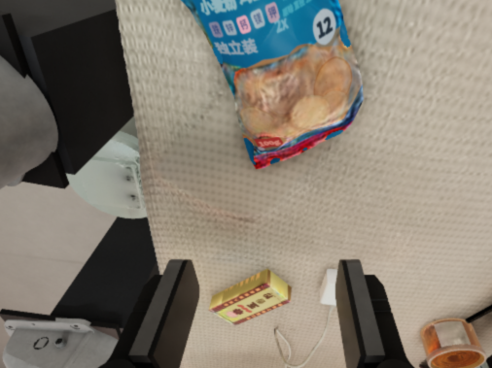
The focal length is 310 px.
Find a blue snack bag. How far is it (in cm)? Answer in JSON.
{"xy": [284, 52], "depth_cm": 21.8}
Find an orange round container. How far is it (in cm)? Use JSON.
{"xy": [446, 327], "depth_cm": 50.1}
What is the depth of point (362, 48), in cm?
24.9
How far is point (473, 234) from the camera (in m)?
0.383
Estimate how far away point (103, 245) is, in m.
0.715
